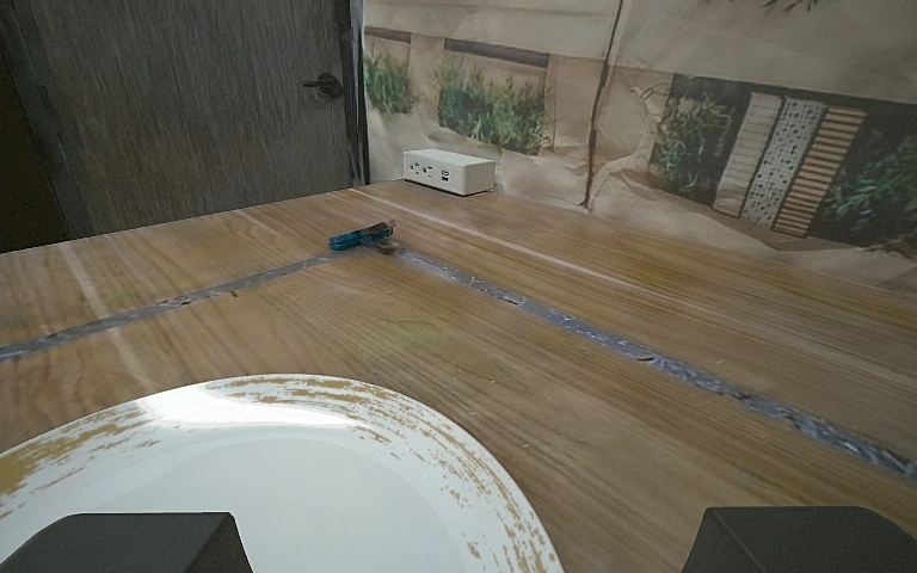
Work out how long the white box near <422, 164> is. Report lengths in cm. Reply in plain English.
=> Around 15.3 cm, longest side.
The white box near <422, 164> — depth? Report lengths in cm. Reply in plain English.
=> It's about 69.0 cm away.
